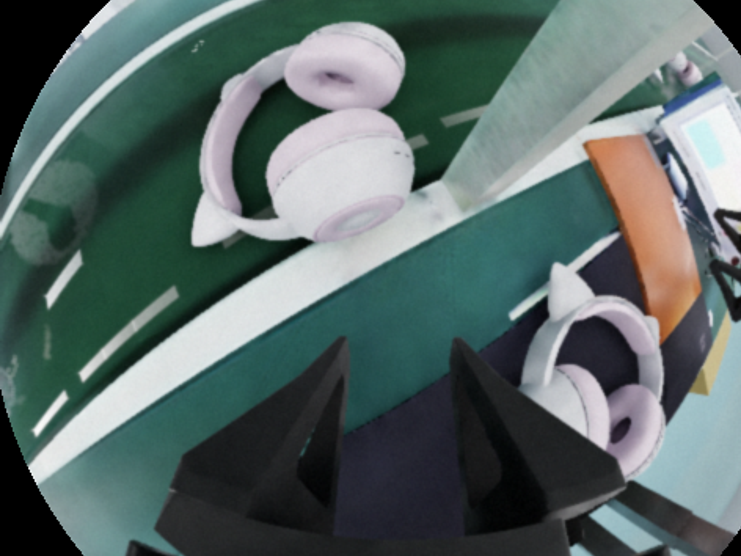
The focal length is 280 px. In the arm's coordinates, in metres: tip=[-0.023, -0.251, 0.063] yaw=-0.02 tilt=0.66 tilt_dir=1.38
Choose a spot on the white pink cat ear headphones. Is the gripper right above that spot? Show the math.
White pink cat ear headphones: pixel (321, 193)
Spot straight below the gripper: (381, 329)
Gap right in the picture ≈ -0.040 m
Gap up in the picture ≈ 0.077 m
Picture right, in the arm's axes = (cos(yaw), sin(yaw)) = (cos(-0.02), sin(-0.02)) = (1.000, -0.020)
Picture up, in the arm's axes = (-sin(yaw), cos(yaw)) = (0.020, 1.000)
Move = gap right * picture right + gap up * picture up = -0.040 * (1.000, -0.020) + 0.077 * (0.020, 1.000) = (-0.038, 0.078) m
Goal = tip + move = (-0.023, -0.251) + (-0.038, 0.078) = (-0.061, -0.173) m
Length of the move = sqrt((-0.038)^2 + 0.078^2) = 0.087 m
Lined up (within 0.02 m)? 0.087 >= 0.02, so no
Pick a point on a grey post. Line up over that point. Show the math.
Grey post: pixel (611, 62)
Spot straight below the gripper: (381, 329)
Gap right in the picture ≈ 0.065 m
Gap up in the picture ≈ 0.099 m
Picture right, in the arm's axes = (cos(yaw), sin(yaw)) = (cos(-0.02), sin(-0.02)) = (1.000, -0.020)
Picture up, in the arm's axes = (-sin(yaw), cos(yaw)) = (0.020, 1.000)
Move = gap right * picture right + gap up * picture up = 0.065 * (1.000, -0.020) + 0.099 * (0.020, 1.000) = (0.067, 0.098) m
Goal = tip + move = (-0.023, -0.251) + (0.067, 0.098) = (0.044, -0.153) m
Length of the move = sqrt(0.067^2 + 0.098^2) = 0.119 m
Lined up to begin with (within 0.02 m)? 0.119 >= 0.02, so no
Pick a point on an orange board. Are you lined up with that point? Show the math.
Orange board: pixel (658, 263)
Spot straight below the gripper: (381, 329)
Gap right in the picture ≈ 0.343 m
Gap up in the picture ≈ 0.070 m
Picture right, in the arm's axes = (cos(yaw), sin(yaw)) = (cos(-0.02), sin(-0.02)) = (1.000, -0.020)
Picture up, in the arm's axes = (-sin(yaw), cos(yaw)) = (0.020, 1.000)
Move = gap right * picture right + gap up * picture up = 0.343 * (1.000, -0.020) + 0.070 * (0.020, 1.000) = (0.344, 0.063) m
Goal = tip + move = (-0.023, -0.251) + (0.344, 0.063) = (0.321, -0.188) m
Length of the move = sqrt(0.344^2 + 0.063^2) = 0.350 m
Lined up (within 0.02 m)? 0.350 >= 0.02, so no
